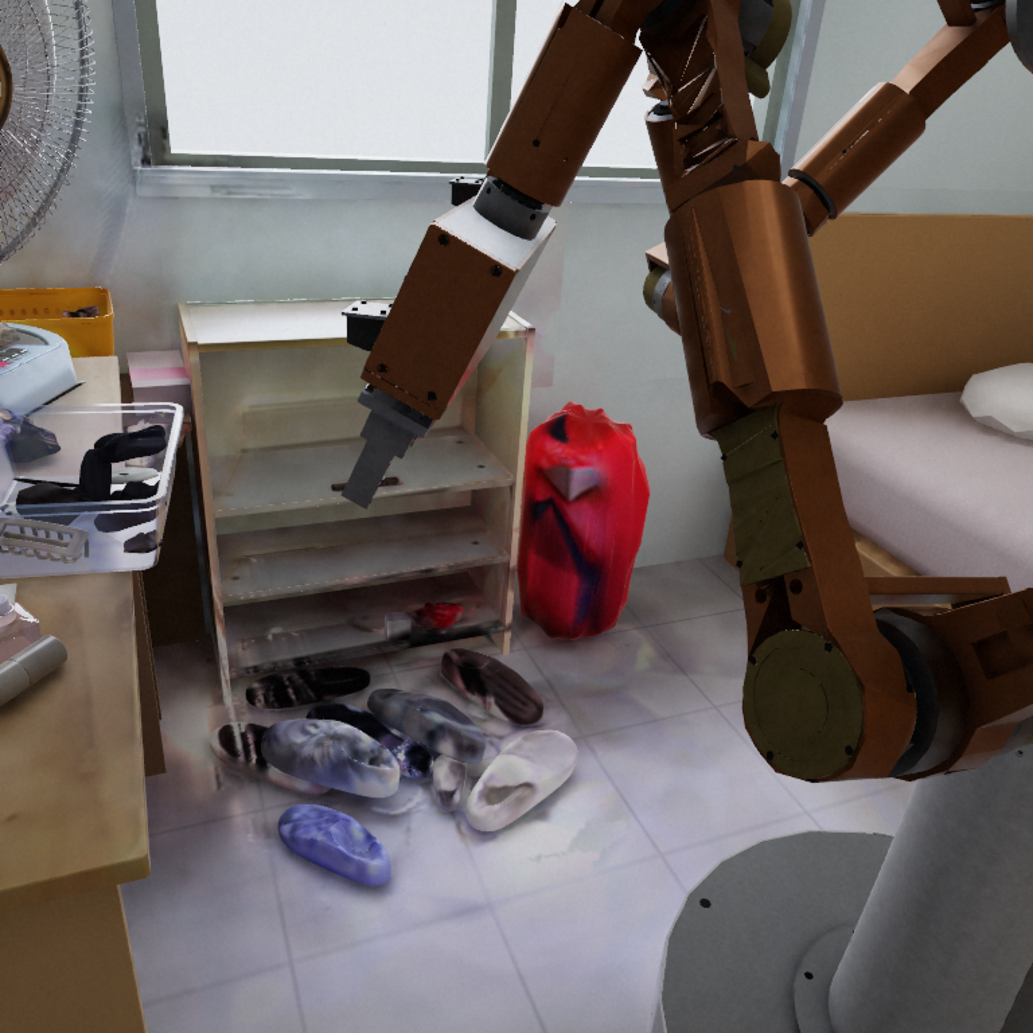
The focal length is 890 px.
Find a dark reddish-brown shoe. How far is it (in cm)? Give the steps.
Position in the image: (502, 693)
Opposite edges: (444, 653), (541, 718)
Span in pixels = √((541 - 444)² + (718 - 653)²) = 117 px
Real span ≈ 24.9 cm
Distance = focal length · real span / span in pixels = 890 · 24.9 / 117 = 189.4 cm
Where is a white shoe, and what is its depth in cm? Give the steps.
Position in the image: (533, 768)
Opposite edges: (499, 753), (537, 804)
Span in pixels = √((537 - 499)² + (804 - 753)²) = 64 px
Real span ≈ 11.1 cm
Distance = focal length · real span / span in pixels = 890 · 11.1 / 64 = 154.4 cm
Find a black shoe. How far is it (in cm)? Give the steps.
Position in the image: (262, 693)
Opposite edges: (246, 698), (369, 673)
Span in pixels = √((369 - 246)² + (698 - 673)²) = 126 px
Real span ≈ 24.2 cm
Distance = focal length · real span / span in pixels = 890 · 24.2 / 126 = 170.9 cm
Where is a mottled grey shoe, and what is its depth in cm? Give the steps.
Position in the image: (343, 770)
Opposite edges: (263, 735), (399, 772)
Span in pixels = √((399 - 263)² + (772 - 735)²) = 141 px
Real span ≈ 24.8 cm
Distance = focal length · real span / span in pixels = 890 · 24.8 / 141 = 156.5 cm
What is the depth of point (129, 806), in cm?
57.4
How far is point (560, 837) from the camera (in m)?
1.503
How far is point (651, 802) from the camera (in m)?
1.589
